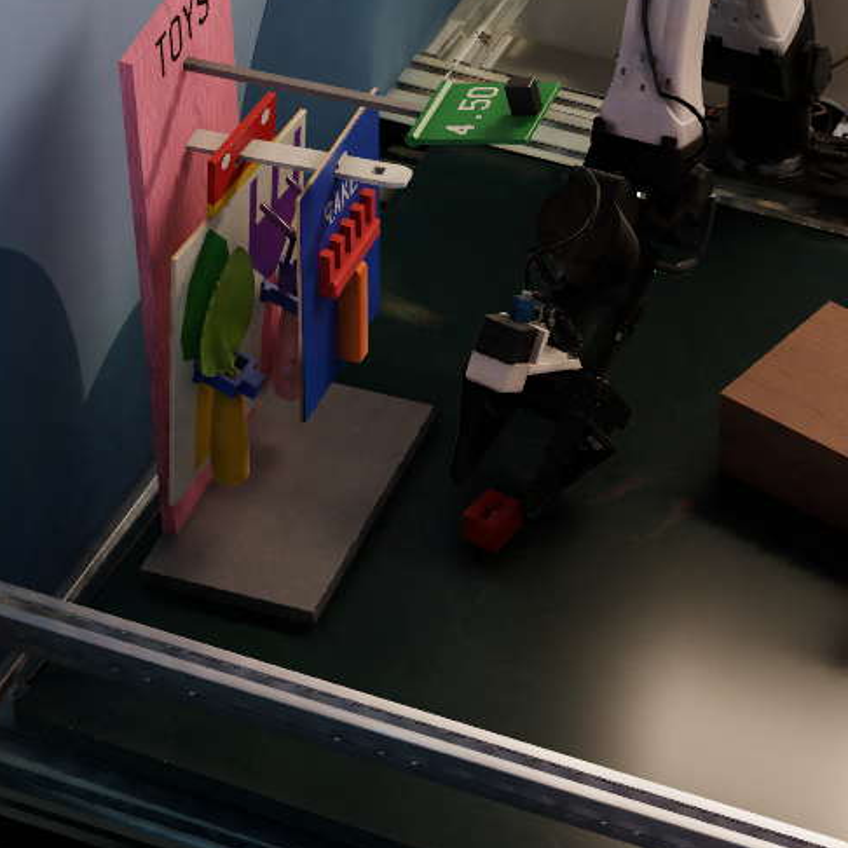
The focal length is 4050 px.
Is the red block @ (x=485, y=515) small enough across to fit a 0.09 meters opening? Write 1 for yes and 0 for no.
1
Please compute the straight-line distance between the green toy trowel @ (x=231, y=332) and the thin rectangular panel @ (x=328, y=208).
roughly 0.13 meters
